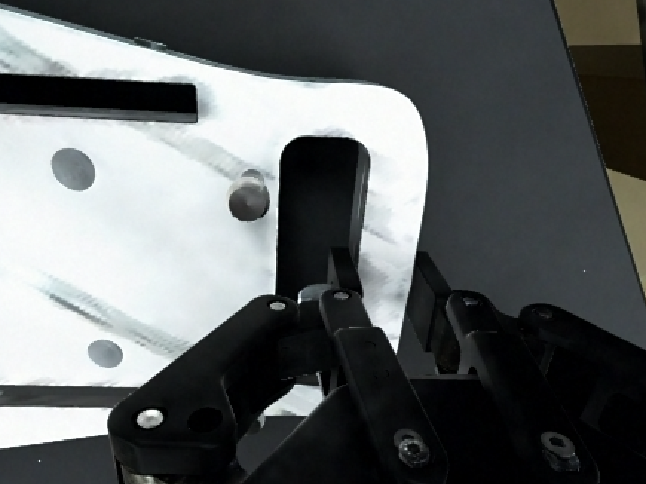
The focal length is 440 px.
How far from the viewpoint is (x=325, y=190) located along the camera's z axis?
7.31 inches

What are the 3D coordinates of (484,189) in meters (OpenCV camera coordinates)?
(0.068, -0.021, 0.197)

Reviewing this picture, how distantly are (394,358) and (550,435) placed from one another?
3.0 centimetres

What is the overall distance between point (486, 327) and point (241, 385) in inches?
2.49

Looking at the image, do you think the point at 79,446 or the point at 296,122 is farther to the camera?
the point at 79,446

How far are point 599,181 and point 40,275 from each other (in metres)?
0.23

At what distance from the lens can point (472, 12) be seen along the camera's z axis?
0.17 metres

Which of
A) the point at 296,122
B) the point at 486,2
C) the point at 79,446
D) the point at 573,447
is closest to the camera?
the point at 573,447

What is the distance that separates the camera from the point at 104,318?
0.508ft

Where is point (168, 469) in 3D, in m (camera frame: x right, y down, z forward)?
(-0.028, 0.041, 0.075)

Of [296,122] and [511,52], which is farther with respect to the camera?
[511,52]

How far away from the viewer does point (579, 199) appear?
0.21 metres

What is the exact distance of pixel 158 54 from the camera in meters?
0.13

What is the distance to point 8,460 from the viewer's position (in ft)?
0.70

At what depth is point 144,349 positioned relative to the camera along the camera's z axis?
161mm

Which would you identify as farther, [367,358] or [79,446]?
[79,446]

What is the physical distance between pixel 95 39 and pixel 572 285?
0.22m

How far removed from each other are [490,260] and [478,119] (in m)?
0.07

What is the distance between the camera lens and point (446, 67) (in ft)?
0.57

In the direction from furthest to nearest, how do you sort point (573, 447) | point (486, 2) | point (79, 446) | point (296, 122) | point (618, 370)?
point (79, 446) > point (486, 2) > point (296, 122) > point (618, 370) > point (573, 447)

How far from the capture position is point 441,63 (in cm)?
17.4

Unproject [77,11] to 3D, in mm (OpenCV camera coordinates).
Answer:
(-81, -75, 149)

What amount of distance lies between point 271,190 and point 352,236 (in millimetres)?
39
